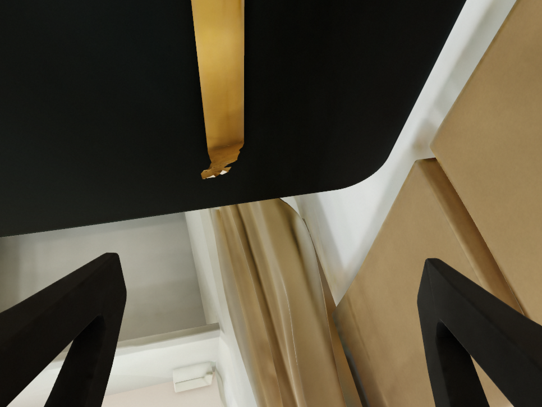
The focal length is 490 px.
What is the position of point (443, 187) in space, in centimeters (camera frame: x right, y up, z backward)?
(18.3, 1.7, -51.7)

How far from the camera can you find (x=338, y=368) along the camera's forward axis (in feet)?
3.088

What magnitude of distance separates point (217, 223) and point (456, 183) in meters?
0.587

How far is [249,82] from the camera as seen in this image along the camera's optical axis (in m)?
0.515

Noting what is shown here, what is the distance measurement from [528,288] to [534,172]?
9.6cm

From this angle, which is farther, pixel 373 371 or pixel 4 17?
pixel 373 371

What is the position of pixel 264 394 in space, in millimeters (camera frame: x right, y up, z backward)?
(-11, -312, -800)

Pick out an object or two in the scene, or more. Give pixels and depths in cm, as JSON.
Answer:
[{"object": "brown tape strip", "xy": [221, 71], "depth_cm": 46.8}, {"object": "small white box", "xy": [188, 380], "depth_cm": 139.6}]

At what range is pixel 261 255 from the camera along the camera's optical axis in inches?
35.51

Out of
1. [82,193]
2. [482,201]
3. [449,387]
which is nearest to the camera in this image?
[449,387]

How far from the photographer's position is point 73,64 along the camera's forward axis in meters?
0.445

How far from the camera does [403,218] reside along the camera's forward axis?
57.3cm

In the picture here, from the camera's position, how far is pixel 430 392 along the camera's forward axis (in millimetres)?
567

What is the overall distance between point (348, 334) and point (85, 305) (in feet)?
2.442

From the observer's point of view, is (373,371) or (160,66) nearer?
(160,66)

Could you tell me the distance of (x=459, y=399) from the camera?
97mm

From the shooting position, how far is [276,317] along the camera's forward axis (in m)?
0.834

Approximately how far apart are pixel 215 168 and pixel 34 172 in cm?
21.3
